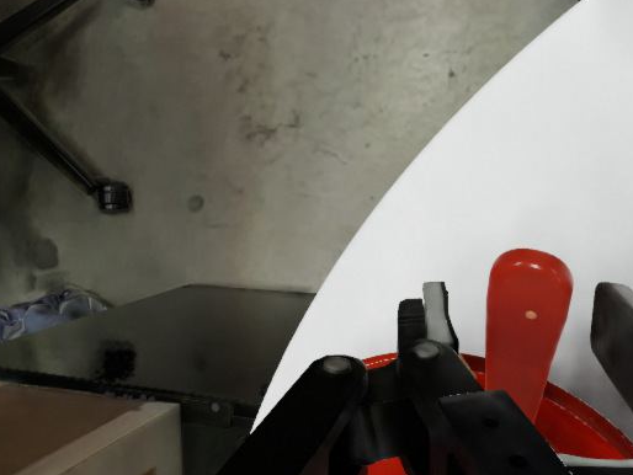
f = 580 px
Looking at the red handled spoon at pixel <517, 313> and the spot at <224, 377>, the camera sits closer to the red handled spoon at pixel <517, 313>.
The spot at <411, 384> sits 11.1 centimeters from the camera.
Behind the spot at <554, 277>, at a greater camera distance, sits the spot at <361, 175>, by 85.0 centimeters.
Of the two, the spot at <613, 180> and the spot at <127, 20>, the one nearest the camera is the spot at <613, 180>.
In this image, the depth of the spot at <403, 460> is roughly 12.1 centimeters.
